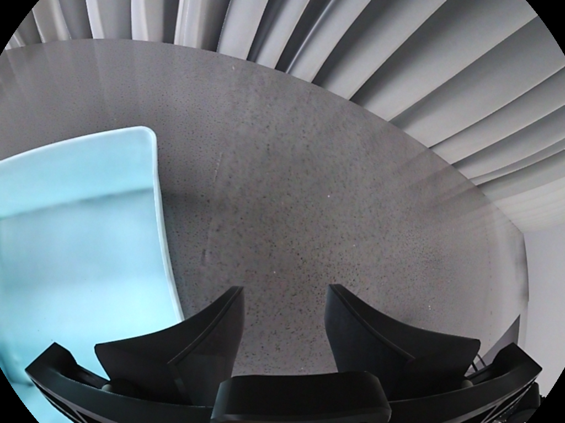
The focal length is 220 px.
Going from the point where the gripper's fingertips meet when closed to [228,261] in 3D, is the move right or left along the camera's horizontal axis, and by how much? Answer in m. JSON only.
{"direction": "left", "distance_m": 0.062}

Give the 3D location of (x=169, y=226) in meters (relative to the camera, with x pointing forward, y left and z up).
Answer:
(0.223, 0.124, -0.017)

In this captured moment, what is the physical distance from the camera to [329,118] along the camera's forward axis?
1.229 ft

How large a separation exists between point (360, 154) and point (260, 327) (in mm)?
326

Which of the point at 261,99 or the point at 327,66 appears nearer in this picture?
the point at 261,99

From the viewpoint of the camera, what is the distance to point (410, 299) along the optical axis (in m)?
0.33

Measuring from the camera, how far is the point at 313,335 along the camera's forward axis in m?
0.25

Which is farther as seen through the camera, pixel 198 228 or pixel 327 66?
pixel 327 66

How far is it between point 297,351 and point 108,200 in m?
0.28

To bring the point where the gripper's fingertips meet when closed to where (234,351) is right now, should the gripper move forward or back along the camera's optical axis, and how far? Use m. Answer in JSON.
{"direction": "back", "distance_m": 0.023}

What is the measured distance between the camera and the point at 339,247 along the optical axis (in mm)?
301

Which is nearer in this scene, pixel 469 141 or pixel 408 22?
pixel 408 22

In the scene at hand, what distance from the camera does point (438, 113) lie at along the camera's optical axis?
0.40 meters

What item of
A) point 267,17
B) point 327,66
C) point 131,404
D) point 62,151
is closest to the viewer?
point 131,404

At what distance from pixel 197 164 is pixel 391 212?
327 millimetres

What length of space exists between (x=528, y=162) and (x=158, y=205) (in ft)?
3.26

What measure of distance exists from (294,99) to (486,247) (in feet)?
2.74

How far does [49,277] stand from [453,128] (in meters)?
0.79

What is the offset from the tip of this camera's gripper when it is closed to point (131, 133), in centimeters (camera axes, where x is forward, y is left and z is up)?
(3.6, 12.0, 10.5)

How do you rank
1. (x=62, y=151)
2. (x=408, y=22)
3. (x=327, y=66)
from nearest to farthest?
(x=62, y=151), (x=408, y=22), (x=327, y=66)

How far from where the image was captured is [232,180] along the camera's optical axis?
268mm

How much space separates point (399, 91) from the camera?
37.0cm

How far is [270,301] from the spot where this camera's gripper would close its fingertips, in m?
0.15

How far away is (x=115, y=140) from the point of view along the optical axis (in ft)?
0.45

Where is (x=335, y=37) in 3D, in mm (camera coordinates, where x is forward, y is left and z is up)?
(278, -86, 286)

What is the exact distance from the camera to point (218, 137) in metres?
0.28

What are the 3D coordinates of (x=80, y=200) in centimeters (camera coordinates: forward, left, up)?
(18.1, 23.1, 1.2)
